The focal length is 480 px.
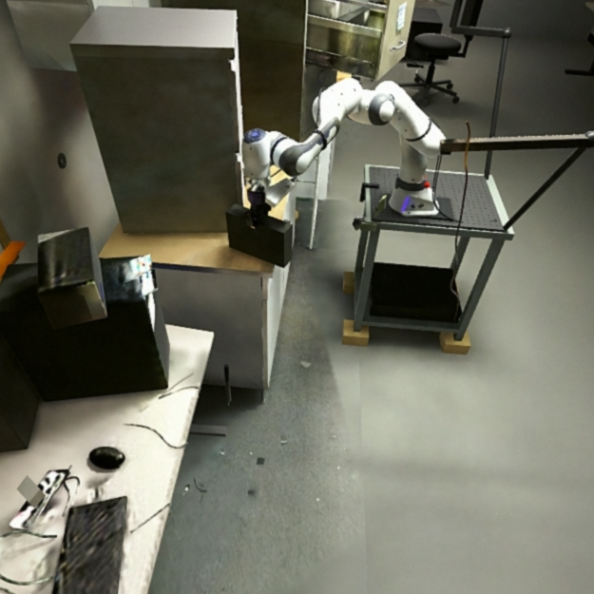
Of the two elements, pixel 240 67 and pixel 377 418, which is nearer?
pixel 240 67

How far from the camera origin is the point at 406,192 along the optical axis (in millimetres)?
2039

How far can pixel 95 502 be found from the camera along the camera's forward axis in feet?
4.437

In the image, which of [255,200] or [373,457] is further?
[373,457]

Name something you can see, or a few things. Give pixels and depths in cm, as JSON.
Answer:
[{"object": "socket strip", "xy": [47, 489], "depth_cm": 135.6}, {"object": "keyboard", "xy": [103, 529], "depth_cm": 129.9}]

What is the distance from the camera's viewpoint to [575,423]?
2.350 metres

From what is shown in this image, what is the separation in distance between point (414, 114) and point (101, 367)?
1.408 metres

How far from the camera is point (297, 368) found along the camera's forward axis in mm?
2532

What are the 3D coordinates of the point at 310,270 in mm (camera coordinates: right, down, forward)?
(88, -171, 3088)

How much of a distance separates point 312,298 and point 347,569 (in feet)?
4.914

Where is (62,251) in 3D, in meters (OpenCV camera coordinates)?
(-0.615, -0.119, 1.269)

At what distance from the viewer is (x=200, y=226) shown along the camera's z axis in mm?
1870

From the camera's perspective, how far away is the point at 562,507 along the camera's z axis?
2.047 meters

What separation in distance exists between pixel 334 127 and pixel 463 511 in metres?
1.661

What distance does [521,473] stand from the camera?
215.3 centimetres

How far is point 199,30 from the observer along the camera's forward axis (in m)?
1.517

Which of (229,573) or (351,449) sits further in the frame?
(351,449)

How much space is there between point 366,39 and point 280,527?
6.486ft
